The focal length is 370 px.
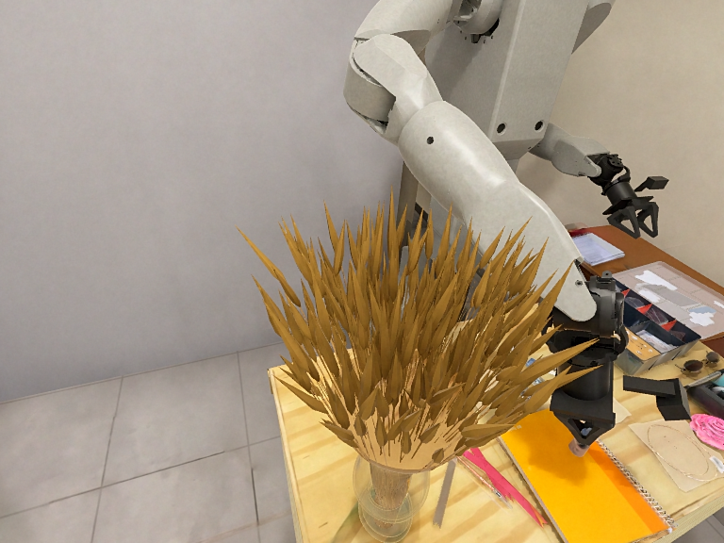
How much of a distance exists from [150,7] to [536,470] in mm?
1434

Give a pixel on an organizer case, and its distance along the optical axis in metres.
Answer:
(644, 282), 0.909 metres

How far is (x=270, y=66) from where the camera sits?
4.056 feet

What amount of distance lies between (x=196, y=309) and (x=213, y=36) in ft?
3.57

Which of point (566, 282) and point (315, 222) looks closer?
point (566, 282)

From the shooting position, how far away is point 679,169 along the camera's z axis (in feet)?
4.35

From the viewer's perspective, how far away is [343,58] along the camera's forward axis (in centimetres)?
129.8

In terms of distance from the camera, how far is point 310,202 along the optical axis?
157.3 cm

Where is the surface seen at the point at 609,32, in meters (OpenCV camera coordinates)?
(0.976, -0.943, 1.475)

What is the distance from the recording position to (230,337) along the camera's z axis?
1851 millimetres

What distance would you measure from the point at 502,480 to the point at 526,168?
71.31 inches

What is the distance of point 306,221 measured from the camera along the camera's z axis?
1.62 m

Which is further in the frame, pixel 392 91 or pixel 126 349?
pixel 126 349

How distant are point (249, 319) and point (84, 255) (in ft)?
2.33

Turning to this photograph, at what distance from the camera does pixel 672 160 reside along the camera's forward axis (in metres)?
1.34

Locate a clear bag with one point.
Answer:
[670, 449]

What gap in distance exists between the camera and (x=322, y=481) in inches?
21.31

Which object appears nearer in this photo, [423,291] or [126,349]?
[423,291]

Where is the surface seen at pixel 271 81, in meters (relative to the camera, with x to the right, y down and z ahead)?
(-0.304, -0.642, 1.264)
